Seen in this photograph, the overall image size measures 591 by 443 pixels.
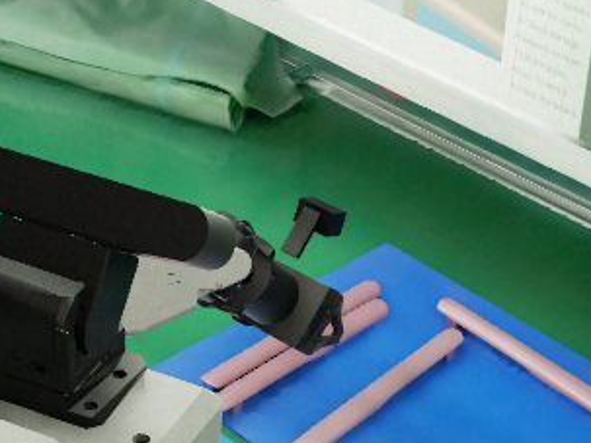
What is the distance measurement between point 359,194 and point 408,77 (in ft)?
2.858

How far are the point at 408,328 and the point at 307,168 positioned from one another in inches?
13.80

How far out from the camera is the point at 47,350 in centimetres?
102.1

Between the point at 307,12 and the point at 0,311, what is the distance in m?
0.601

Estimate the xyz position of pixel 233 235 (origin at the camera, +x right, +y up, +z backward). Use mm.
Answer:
(-33, -7, -1040)

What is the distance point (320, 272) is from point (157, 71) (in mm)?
418

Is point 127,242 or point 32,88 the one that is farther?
point 32,88

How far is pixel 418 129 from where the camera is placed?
2.500 metres

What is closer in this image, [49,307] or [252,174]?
[49,307]

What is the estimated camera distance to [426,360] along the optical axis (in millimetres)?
2053

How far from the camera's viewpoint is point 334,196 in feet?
7.739

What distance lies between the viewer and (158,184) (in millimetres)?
2363

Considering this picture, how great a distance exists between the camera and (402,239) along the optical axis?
7.503ft

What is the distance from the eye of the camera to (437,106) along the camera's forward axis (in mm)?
1487

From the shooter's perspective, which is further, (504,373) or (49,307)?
(504,373)

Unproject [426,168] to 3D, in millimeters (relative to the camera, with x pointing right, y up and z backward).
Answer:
(162, 65, -2422)

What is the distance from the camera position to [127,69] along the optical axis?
250.3 cm
